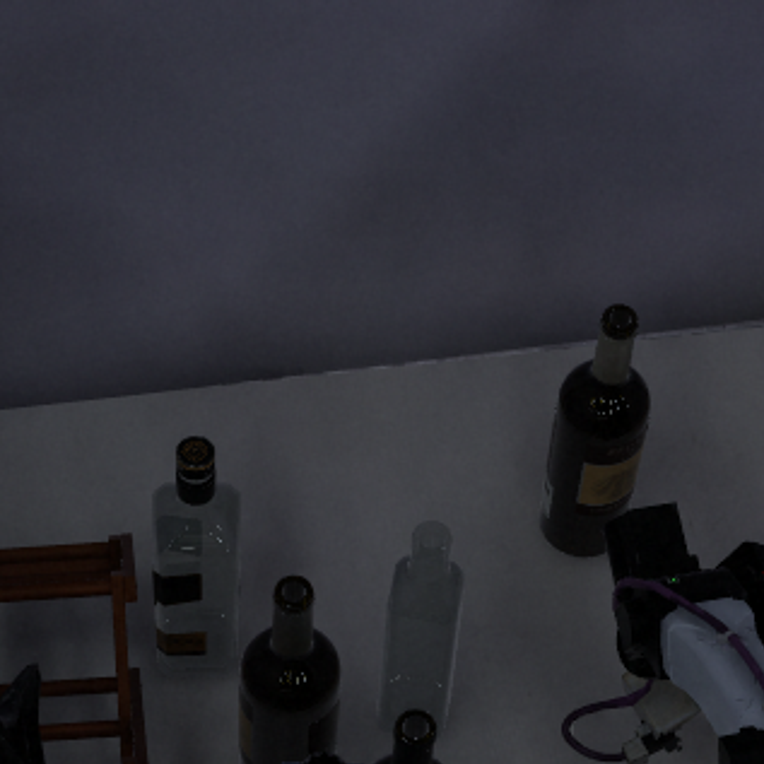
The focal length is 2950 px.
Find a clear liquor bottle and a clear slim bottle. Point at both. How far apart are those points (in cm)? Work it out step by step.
Clear liquor bottle: pixel (189, 550), depth ≈ 220.1 cm
Clear slim bottle: pixel (422, 647), depth ≈ 223.7 cm
Difference in the image plane ≈ 18.6 cm
Depth difference = 223.7 − 220.1 = 3.6 cm
Distance = √(difference in the image plane² + depth difference²) = √(18.6² + 3.6²) = 18.9 cm
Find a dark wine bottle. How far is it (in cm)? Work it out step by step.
Pixel: (297, 721)
Opposite edges: (238, 698), (339, 698)
Span in the image = 339 − 238 = 101 px
Physical span ≈ 7.3 cm
Depth = focal length × physical span ÷ span in the image = 2950 × 7.3 ÷ 101 = 213.2 cm
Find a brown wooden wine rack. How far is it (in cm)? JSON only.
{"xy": [87, 574], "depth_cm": 223.2}
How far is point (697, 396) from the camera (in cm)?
258.4
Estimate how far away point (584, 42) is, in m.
2.314
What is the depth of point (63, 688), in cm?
223.8
